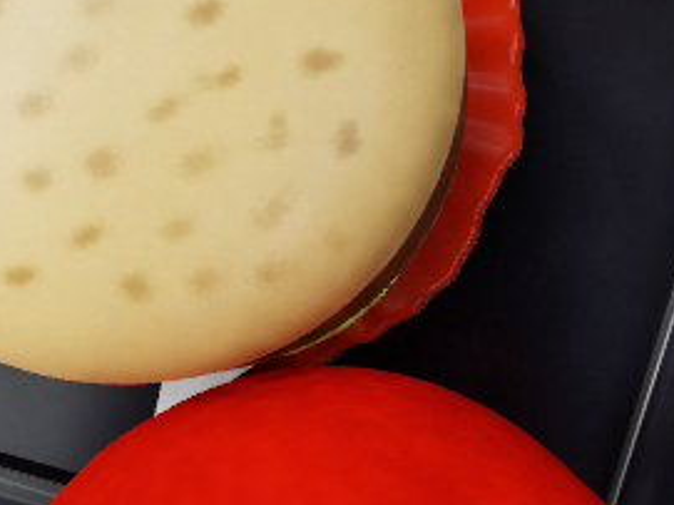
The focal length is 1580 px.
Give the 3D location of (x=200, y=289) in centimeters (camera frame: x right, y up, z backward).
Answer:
(-1.3, -0.4, -15.1)

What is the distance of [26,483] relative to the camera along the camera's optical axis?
0.697ft

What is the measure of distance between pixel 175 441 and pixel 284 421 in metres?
0.012

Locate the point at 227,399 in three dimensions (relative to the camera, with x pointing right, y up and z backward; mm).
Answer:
(-11, -15, -161)

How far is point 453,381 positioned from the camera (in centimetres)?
21.1

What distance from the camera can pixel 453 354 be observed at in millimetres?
211

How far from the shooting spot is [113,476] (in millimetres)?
159

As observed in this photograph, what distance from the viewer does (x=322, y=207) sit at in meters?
0.150

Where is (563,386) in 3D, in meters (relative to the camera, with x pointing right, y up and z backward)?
(0.030, -0.018, -0.211)

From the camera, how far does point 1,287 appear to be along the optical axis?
152 mm

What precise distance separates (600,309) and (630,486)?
2.4cm

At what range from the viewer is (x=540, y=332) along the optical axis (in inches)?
8.27

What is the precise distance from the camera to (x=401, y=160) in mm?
152

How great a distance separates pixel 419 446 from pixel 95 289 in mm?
34

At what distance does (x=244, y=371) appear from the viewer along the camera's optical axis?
19.3cm
